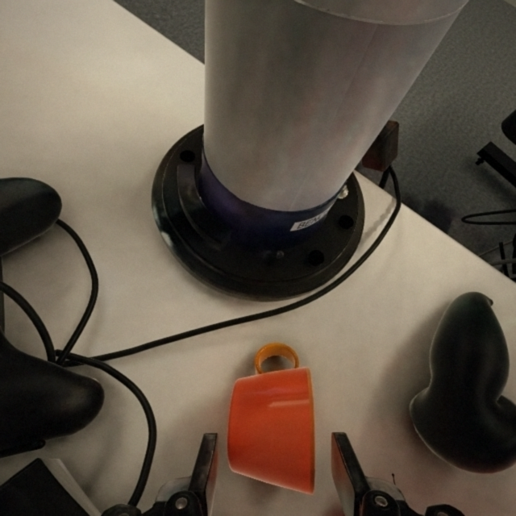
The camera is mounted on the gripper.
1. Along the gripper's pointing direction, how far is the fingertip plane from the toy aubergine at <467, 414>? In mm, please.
13 mm
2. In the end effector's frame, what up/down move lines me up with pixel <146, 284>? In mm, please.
up by 71 mm
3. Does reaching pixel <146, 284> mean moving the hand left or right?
left
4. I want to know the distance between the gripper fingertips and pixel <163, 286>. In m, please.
0.118 m
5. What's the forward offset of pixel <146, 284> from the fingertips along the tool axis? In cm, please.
6.3 cm
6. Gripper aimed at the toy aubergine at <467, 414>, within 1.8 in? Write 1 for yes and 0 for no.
0
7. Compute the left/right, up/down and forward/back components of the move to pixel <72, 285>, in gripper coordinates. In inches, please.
left by 5.0 in, up by 2.8 in, forward by 2.2 in
